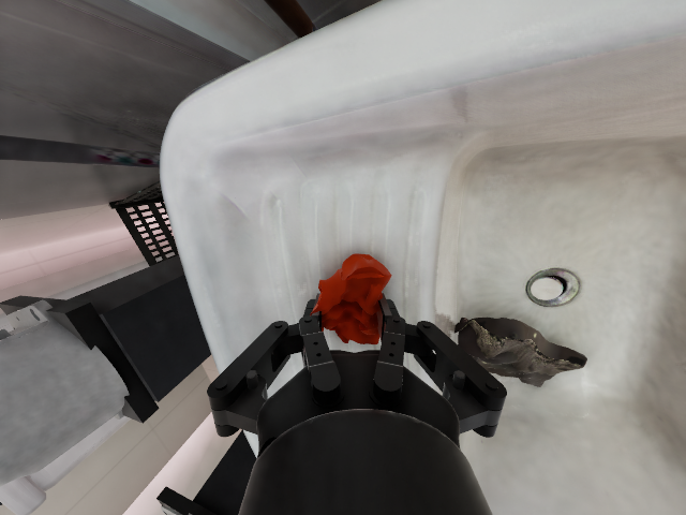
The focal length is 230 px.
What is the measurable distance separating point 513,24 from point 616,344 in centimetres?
47.6

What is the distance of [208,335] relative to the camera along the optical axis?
188 millimetres

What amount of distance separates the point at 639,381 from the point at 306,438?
0.50 meters

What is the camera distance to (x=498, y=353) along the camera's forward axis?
33.1 centimetres

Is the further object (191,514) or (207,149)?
(191,514)

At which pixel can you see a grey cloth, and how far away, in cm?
(497, 338), 32.0 cm

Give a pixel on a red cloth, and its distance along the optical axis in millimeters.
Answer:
(343,296), 176 millimeters

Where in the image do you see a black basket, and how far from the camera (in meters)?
[121, 204], 0.744 meters

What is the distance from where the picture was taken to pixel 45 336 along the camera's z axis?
0.813ft

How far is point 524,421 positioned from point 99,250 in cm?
208.8

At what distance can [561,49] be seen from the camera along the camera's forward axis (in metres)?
0.07

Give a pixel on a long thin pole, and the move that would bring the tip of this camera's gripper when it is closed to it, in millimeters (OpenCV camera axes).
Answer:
(30, 147), offset (-330, -155, 45)

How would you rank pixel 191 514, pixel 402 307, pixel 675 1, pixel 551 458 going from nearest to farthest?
pixel 675 1, pixel 402 307, pixel 551 458, pixel 191 514

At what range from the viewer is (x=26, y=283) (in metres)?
1.07

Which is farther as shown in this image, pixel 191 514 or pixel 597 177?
pixel 191 514

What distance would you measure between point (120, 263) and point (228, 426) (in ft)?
4.72

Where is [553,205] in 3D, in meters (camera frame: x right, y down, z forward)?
(0.283, -0.070, 0.312)

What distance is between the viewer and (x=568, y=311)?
35.7 centimetres

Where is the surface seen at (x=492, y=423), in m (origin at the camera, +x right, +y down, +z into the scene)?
(0.067, 0.074, 0.104)

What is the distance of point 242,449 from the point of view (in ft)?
1.85

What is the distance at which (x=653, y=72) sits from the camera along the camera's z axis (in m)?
0.09
